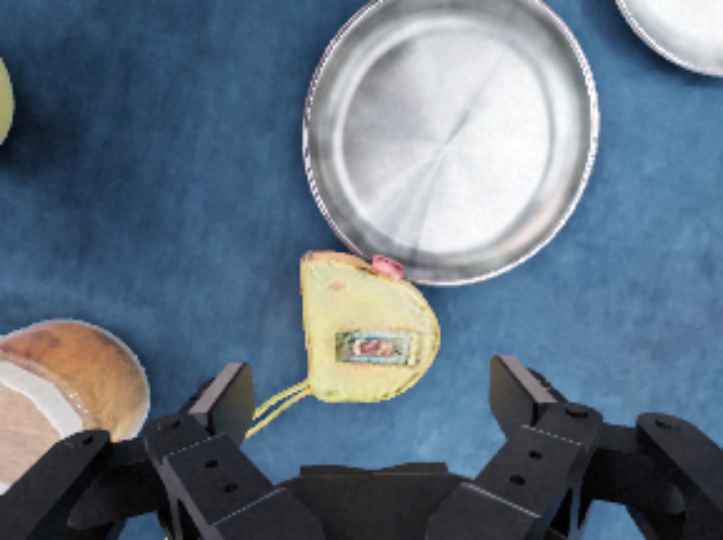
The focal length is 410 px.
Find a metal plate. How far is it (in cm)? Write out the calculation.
Pixel: (481, 71)
Endpoints: (303, 130), (597, 130)
Size in the image = 597 - 303 = 294 px
Physical size ≈ 13.8 cm
Distance from the camera = focal length × physical size / size in the image = 410 × 13.8 / 294 = 19.2 cm
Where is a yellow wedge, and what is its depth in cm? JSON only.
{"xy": [361, 306], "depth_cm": 19.1}
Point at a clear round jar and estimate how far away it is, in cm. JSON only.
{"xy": [98, 361], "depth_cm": 20.4}
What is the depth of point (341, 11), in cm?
19.2
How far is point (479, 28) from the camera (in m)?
0.191
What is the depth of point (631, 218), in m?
0.213
